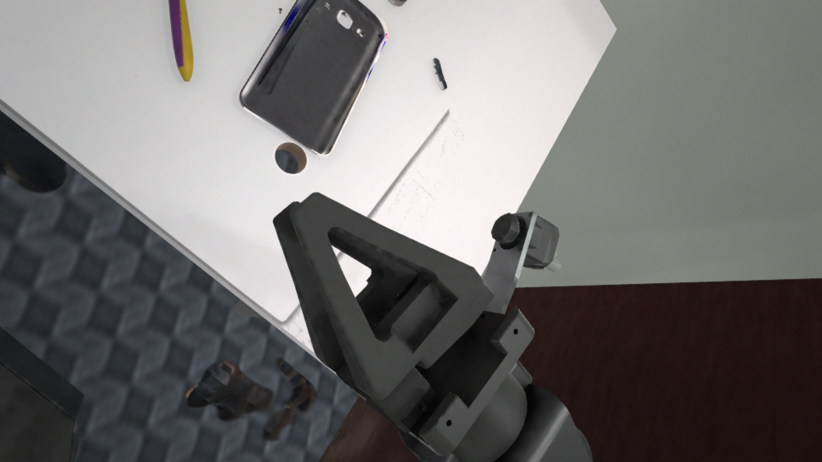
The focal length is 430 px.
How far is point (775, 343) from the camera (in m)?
0.531
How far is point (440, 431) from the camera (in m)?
0.157
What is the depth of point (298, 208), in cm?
16.8
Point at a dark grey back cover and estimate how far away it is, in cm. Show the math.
Location: (331, 66)
Edges: (273, 38), (361, 92)
Span in the image = sqrt((361 - 273)^2 + (92 - 38)^2) = 103 px
Real span ≈ 7.3 cm
Distance from the camera = focal length * real span / span in the image = 430 * 7.3 / 103 = 30.5 cm
